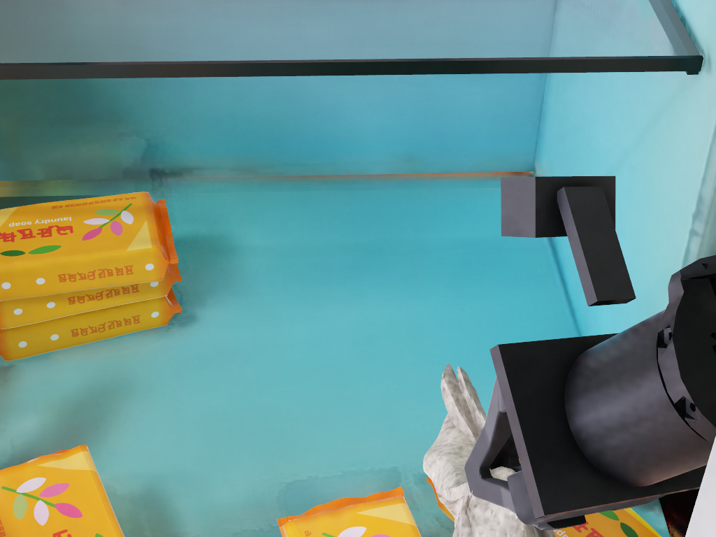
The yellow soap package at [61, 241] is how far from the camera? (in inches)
31 inches.
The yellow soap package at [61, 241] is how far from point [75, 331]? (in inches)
3 inches.
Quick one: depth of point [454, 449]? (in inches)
25 inches.
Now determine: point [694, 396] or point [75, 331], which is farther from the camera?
Point [75, 331].
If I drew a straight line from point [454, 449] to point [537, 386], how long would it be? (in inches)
6 inches.
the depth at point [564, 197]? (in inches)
20 inches.
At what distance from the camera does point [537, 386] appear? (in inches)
19 inches.
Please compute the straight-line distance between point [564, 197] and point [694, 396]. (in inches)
4 inches.
